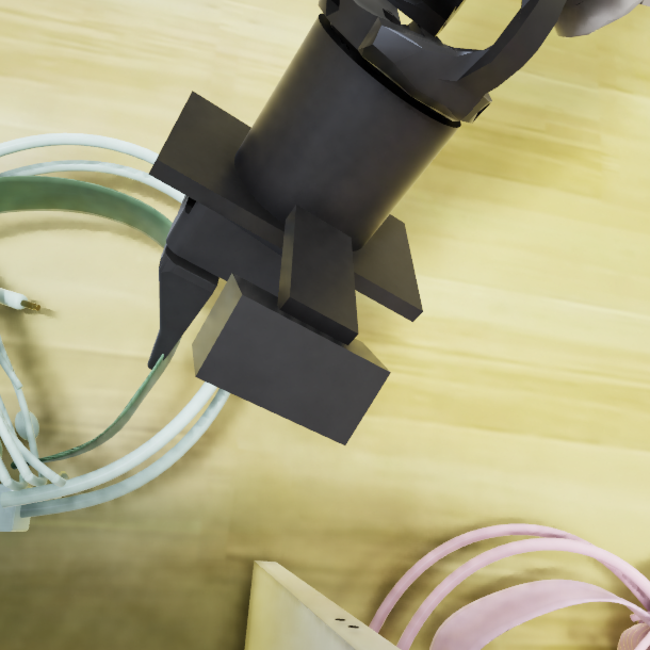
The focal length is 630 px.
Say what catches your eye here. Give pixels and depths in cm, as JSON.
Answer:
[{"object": "pink headphones", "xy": [510, 611], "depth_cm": 29.8}, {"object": "green headphones", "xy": [3, 508], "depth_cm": 23.9}]

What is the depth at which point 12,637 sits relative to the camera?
294 millimetres

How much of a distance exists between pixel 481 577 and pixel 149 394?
0.688 feet

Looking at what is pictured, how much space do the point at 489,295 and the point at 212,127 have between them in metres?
0.230

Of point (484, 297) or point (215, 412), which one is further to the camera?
point (484, 297)

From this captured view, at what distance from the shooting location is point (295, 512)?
1.105 feet

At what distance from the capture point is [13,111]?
1.181 ft

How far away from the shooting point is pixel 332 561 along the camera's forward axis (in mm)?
335

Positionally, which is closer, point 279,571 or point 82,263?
point 279,571

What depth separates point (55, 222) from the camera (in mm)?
349

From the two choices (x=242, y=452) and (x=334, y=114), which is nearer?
(x=334, y=114)

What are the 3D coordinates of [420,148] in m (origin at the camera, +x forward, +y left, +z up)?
(0.194, -0.029, 0.054)

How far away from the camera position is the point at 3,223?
342 mm

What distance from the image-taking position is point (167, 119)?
1.245ft

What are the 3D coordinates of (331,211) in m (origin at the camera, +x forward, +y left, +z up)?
(0.202, -0.002, 0.037)

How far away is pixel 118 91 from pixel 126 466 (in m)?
0.242

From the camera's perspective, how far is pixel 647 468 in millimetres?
389

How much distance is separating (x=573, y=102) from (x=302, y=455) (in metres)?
0.318
